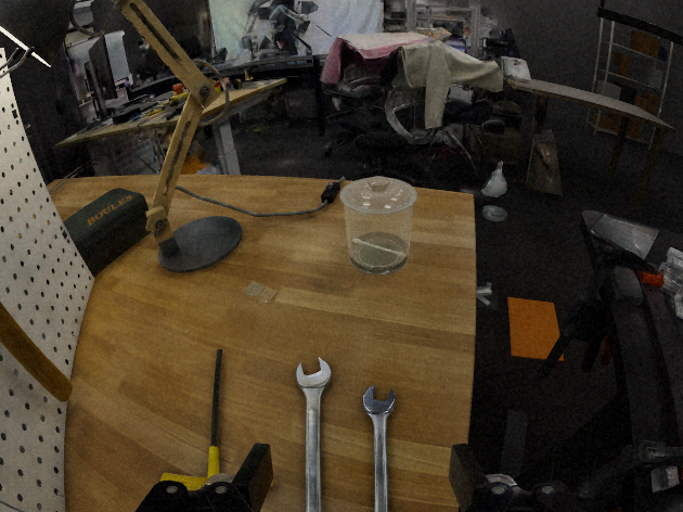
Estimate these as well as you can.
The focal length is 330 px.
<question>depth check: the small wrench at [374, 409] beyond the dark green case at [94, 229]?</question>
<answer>no</answer>
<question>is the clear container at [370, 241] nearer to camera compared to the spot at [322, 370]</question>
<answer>no</answer>
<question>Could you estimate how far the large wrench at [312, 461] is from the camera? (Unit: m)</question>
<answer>0.241 m</answer>
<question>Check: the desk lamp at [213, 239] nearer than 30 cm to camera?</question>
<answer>no</answer>
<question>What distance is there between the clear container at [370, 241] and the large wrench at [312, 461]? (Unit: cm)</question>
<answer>24.9 cm</answer>
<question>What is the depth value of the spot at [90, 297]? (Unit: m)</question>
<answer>0.431 m</answer>
